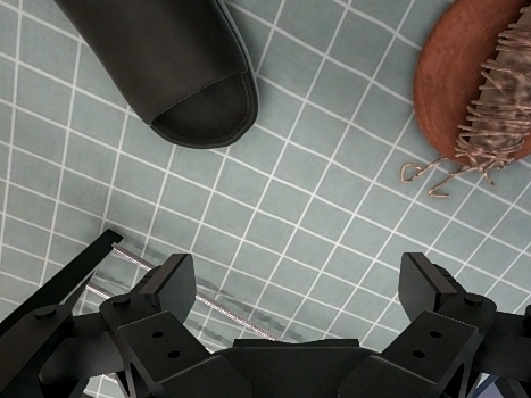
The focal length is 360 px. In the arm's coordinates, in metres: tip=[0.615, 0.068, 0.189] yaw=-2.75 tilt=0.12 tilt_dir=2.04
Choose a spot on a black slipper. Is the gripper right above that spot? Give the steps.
Black slipper: pixel (197, 63)
Where the gripper would land: (294, 153)
Offset right in the image ≈ -0.069 m
Offset up in the image ≈ 0.078 m
Image right, in the arm's axes = (cos(yaw), sin(yaw)) = (cos(-2.75), sin(-2.75)) = (-0.924, -0.382)
Image up, in the arm's axes = (-sin(yaw), cos(yaw)) = (0.382, -0.924)
Move = offset right × image right + offset up × image up = -0.069 × (-0.924, -0.382) + 0.078 × (0.382, -0.924) = (0.094, -0.046) m
Target = tip + move = (0.615, 0.068) + (0.094, -0.046) = (0.709, 0.022) m
Distance to move = √(0.094² + (-0.046)²) = 0.105 m
Lined up (within 0.02 m)? 0.105 ≥ 0.02, so no
